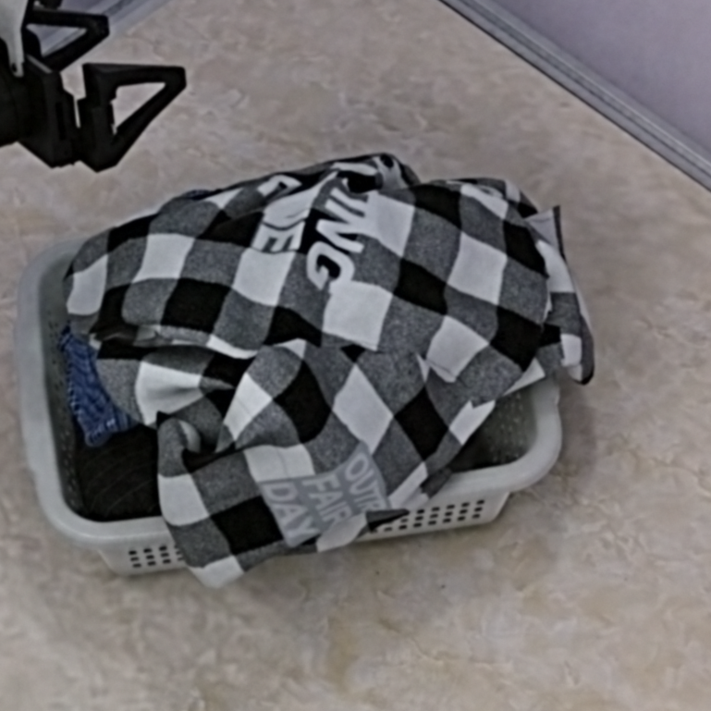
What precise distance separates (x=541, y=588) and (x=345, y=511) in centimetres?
19.6

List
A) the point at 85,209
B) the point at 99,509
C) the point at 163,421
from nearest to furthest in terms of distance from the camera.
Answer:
the point at 163,421 < the point at 99,509 < the point at 85,209

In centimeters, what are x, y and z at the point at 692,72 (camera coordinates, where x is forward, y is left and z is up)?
(204.1, -26.0, 21.9)

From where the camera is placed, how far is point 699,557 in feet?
6.057

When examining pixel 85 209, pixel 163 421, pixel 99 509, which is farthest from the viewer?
pixel 85 209

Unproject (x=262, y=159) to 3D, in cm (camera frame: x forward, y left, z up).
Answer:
(207.0, 7.3, 15.4)

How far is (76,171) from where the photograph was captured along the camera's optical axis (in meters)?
2.065

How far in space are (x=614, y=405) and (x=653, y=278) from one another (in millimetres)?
122

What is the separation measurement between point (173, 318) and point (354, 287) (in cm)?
12.6

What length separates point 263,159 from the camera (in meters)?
2.070

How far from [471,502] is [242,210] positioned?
10.26 inches

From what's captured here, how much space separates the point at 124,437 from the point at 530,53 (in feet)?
1.806

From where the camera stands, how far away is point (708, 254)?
2.006 m

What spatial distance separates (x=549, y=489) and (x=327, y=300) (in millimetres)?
274

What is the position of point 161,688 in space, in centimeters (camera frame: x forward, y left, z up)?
(179.0, 13.2, -22.5)

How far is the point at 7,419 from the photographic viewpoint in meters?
1.925

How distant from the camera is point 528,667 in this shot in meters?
1.796

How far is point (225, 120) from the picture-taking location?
2095mm

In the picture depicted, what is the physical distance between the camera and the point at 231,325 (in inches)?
65.21

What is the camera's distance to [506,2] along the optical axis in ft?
7.140

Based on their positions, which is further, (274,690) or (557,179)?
(557,179)

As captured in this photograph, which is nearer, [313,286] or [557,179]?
[313,286]

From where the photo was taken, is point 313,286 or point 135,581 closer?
point 313,286
